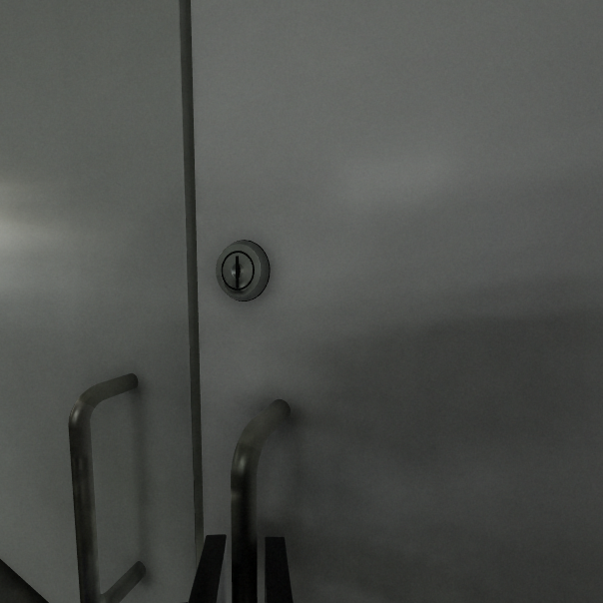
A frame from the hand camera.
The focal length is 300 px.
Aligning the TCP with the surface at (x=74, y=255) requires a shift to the left.
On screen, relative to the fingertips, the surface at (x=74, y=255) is higher.
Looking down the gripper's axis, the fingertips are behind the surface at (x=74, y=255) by 1.6 in.
